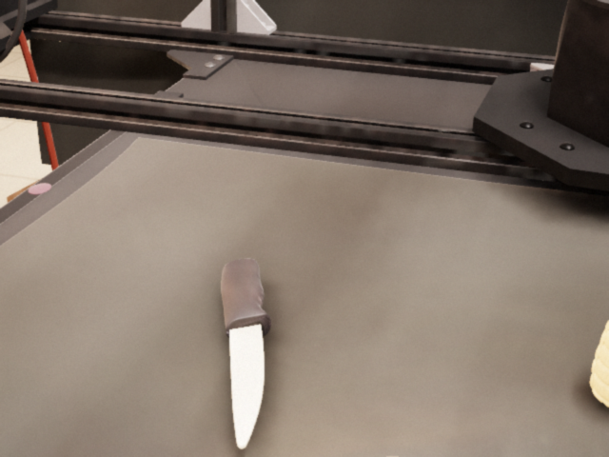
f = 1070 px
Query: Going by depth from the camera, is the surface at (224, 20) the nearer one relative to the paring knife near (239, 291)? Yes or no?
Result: no
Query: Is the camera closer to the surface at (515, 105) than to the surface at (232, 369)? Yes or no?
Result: no
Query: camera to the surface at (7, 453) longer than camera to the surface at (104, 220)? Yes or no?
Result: no
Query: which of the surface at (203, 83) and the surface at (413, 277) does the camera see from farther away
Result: the surface at (203, 83)
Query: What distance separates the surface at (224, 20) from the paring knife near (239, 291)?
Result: 40.7 cm
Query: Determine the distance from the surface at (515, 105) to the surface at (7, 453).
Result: 37.2 cm
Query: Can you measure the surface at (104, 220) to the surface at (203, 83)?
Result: 23.6 cm
